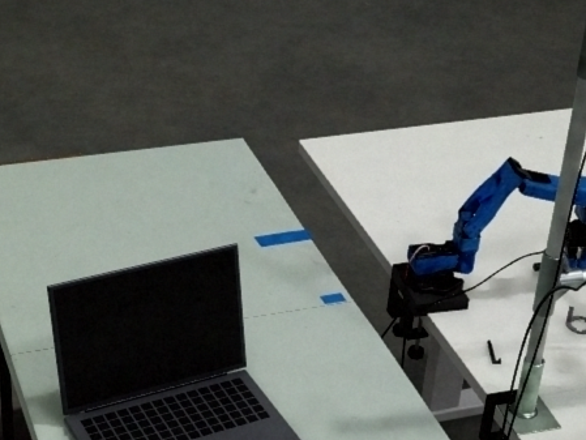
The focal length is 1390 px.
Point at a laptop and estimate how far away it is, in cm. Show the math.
Position in the image: (110, 328)
Edges: (61, 407), (245, 351)
Apparent span = √((245 − 61)² + (407 − 351)²) = 192 px
Real span ≈ 30.8 cm
Distance from the camera = focal length × real span ÷ apparent span = 1390 × 30.8 ÷ 192 = 223.0 cm
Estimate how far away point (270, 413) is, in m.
2.147
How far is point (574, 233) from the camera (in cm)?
243.8
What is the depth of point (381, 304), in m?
3.732
